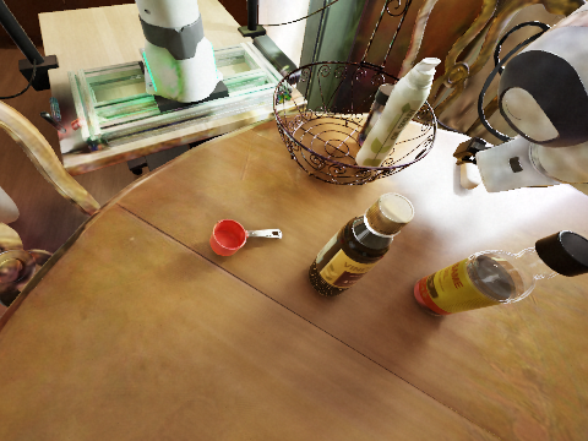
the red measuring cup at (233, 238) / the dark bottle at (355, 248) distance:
8.8 inches
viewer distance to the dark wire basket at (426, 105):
19.3 inches
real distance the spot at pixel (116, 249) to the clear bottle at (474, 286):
20.0 inches
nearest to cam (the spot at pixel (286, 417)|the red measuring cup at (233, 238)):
The spot at pixel (286, 417)
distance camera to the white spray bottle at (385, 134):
17.5 inches
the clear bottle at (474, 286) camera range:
12.1 inches
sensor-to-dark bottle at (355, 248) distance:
10.1 inches
